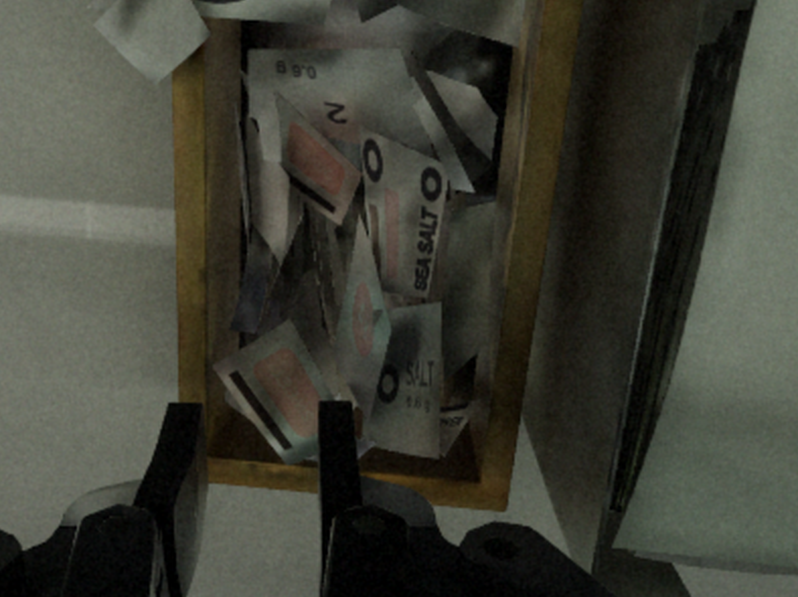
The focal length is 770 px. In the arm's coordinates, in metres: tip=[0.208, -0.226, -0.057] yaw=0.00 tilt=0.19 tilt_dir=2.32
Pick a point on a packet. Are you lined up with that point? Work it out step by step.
Packet: pixel (266, 365)
Going straight down, the gripper lands at: (290, 378)
Offset right in the picture ≈ -0.006 m
Offset up in the picture ≈ 0.004 m
Picture right, in the arm's axes = (cos(yaw), sin(yaw)) = (cos(0.00), sin(0.00)) = (1.000, 0.000)
Picture up, in the arm's axes = (-sin(yaw), cos(yaw)) = (0.000, 1.000)
Move = offset right × picture right + offset up × picture up = -0.006 × (1.000, 0.000) + 0.004 × (0.000, 1.000) = (-0.006, 0.004) m
New position = tip + move = (0.208, -0.226) + (-0.006, 0.004) = (0.202, -0.222) m
Distance to move = √((-0.006)² + 0.004²) = 0.007 m
Lined up (within 0.02 m)? 0.007 < 0.02, so yes
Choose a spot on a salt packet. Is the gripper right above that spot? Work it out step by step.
Salt packet: pixel (400, 249)
Going straight down, the gripper lands at: (290, 378)
Offset right in the picture ≈ 0.027 m
Offset up in the picture ≈ 0.033 m
Picture right, in the arm's axes = (cos(yaw), sin(yaw)) = (cos(0.00), sin(0.00)) = (1.000, 0.000)
Picture up, in the arm's axes = (-sin(yaw), cos(yaw)) = (0.000, 1.000)
Move = offset right × picture right + offset up × picture up = 0.027 × (1.000, 0.000) + 0.033 × (0.000, 1.000) = (0.027, 0.033) m
New position = tip + move = (0.208, -0.226) + (0.027, 0.033) = (0.235, -0.193) m
Distance to move = √(0.027² + 0.033²) = 0.043 m
Lined up (within 0.02 m)? 0.043 ≥ 0.02, so no
